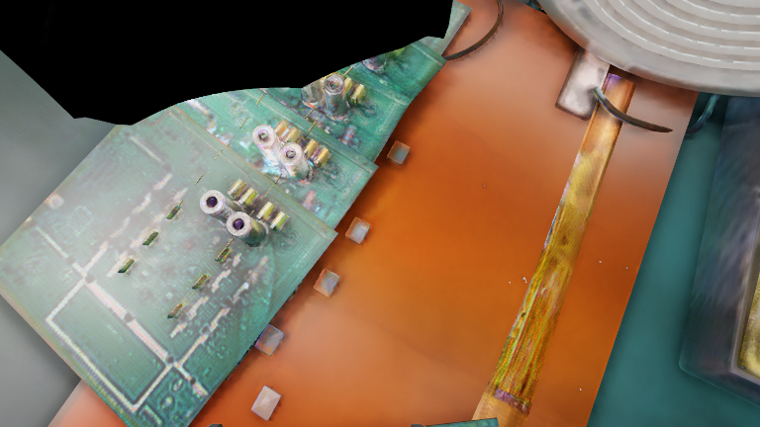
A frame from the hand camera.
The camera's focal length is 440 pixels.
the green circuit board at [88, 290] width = 4.8 inches.
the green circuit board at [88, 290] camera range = 8.2 inches.
